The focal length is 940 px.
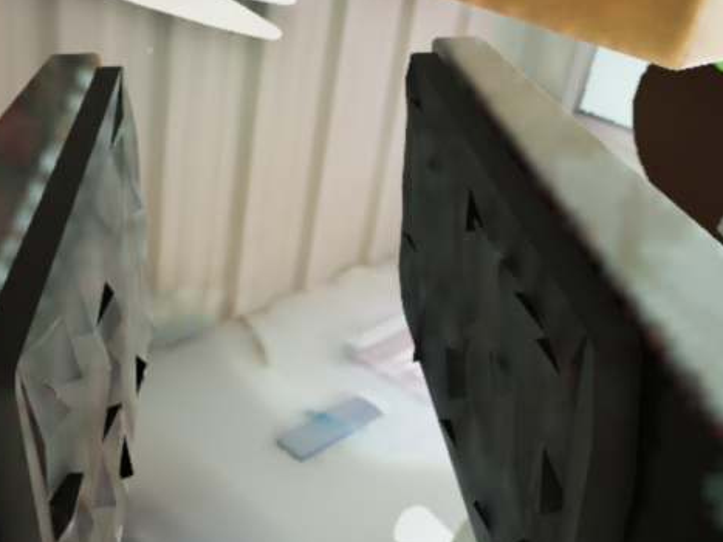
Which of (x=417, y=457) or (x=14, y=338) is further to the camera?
(x=417, y=457)

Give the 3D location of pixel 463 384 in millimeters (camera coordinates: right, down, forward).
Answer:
(6, 7, 61)

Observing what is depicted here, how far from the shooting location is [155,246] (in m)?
0.241

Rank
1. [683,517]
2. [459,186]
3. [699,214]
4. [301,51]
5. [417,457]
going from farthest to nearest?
1. [699,214]
2. [417,457]
3. [301,51]
4. [459,186]
5. [683,517]

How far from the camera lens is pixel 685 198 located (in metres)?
0.546

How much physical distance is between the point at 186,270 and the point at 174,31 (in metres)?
0.068

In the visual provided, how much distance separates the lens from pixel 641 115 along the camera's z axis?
1.464 ft

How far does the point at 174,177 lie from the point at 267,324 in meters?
0.074

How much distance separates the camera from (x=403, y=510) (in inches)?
17.33

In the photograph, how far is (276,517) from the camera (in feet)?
1.158

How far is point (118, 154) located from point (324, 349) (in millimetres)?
264

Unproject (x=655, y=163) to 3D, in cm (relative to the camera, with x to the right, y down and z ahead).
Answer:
(14.7, -5.4, 48.7)

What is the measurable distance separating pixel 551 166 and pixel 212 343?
0.763 feet

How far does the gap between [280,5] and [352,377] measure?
0.510 ft

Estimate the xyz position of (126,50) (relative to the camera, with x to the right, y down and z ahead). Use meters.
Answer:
(-0.053, -0.049, 0.206)

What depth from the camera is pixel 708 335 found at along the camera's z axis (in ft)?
0.124

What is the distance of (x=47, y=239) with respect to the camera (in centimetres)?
4.6

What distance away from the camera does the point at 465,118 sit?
62 millimetres

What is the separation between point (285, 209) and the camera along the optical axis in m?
0.276

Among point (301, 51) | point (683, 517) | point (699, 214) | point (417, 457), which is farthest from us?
point (699, 214)

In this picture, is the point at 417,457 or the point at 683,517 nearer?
the point at 683,517

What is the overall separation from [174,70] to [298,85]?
4.5 centimetres

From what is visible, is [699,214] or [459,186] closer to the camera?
[459,186]
